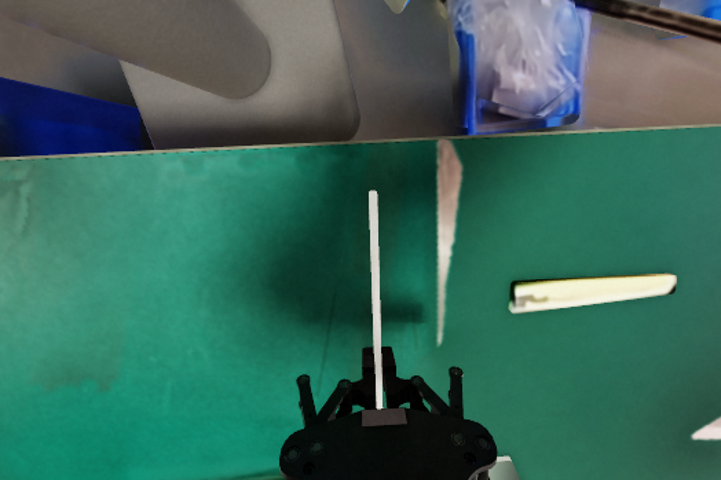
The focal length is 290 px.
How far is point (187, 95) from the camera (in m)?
0.621
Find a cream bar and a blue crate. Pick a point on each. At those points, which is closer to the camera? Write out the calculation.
Cream bar: pixel (606, 288), depth: about 21.9 cm
Blue crate: pixel (507, 73), depth: about 63.3 cm
Compare the depths: 21.9 < 63.3
Closer to the camera: cream bar
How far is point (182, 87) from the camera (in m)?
0.617
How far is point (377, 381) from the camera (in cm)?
18.1
